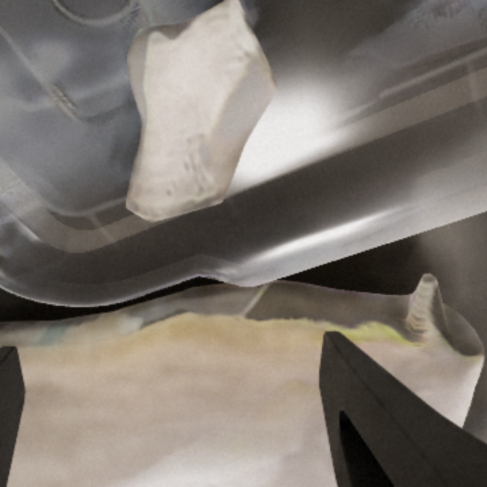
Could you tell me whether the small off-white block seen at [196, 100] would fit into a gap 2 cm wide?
Nope.
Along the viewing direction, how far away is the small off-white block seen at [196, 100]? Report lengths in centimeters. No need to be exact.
About 16 cm.
